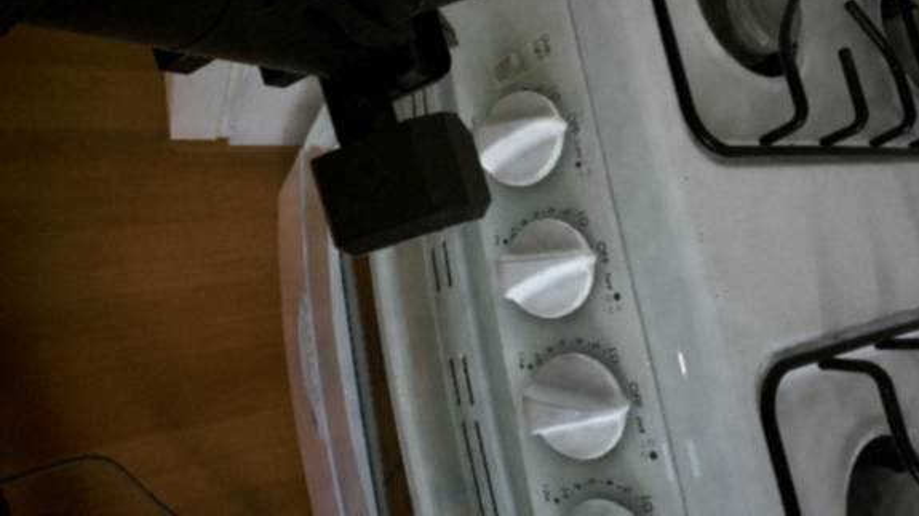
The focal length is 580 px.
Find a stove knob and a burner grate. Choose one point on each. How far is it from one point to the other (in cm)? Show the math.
Stove knob: at (563, 269), depth ≈ 28.1 cm
Burner grate: at (823, 363), depth ≈ 30.2 cm
Gap in the image plane ≈ 14.6 cm
Depth gap = 30.2 − 28.1 = 2.1 cm
Straight-line distance = √(gap in the image plane² + depth gap²) = √(14.6² + 2.1²) = 14.8 cm
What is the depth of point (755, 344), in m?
0.278
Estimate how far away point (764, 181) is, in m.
0.314
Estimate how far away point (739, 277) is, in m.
0.284
